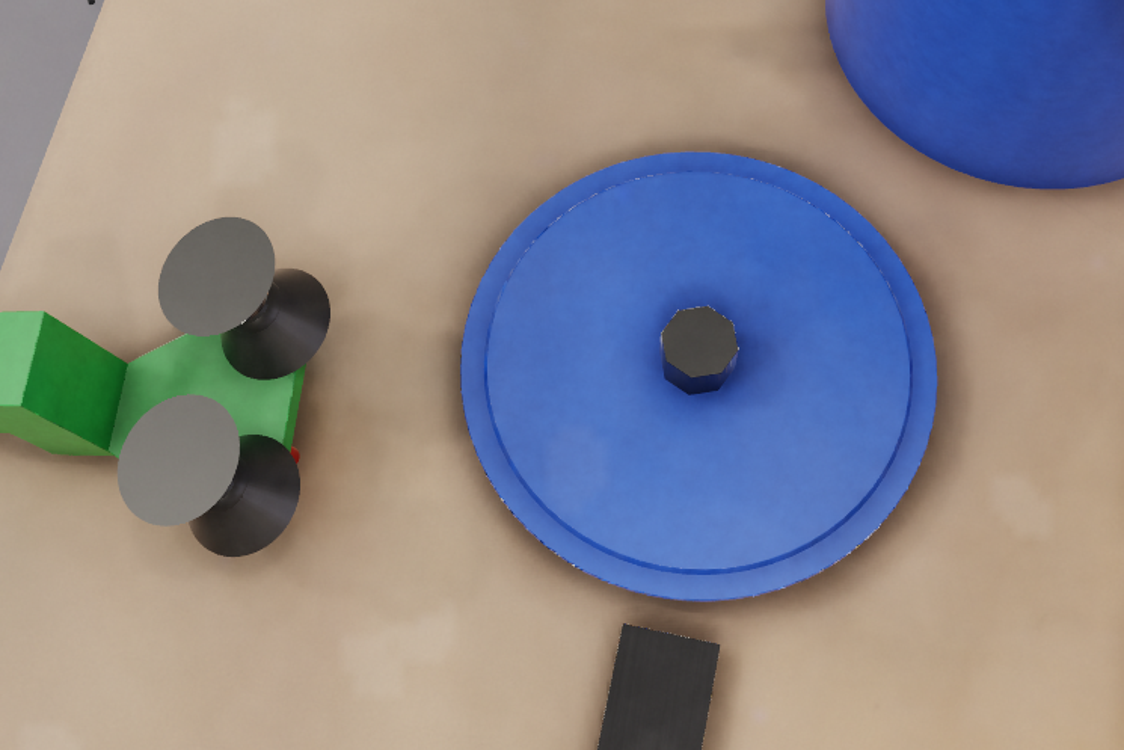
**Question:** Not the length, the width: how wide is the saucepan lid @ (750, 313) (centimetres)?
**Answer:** approximately 16.1 cm

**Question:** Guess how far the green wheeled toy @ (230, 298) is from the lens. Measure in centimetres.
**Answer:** approximately 44.0 cm

